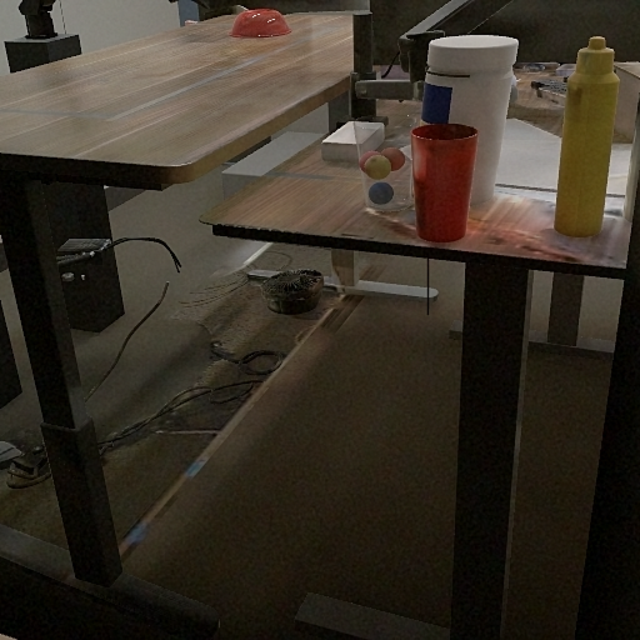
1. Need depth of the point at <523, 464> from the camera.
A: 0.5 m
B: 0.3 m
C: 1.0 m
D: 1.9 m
D: 1.9 m
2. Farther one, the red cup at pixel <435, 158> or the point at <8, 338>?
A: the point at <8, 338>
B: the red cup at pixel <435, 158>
A: the point at <8, 338>
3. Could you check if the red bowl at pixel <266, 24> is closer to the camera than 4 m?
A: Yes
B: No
A: Yes
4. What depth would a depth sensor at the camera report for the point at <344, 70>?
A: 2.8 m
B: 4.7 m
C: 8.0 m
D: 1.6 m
D: 1.6 m
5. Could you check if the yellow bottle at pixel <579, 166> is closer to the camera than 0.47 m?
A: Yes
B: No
B: No
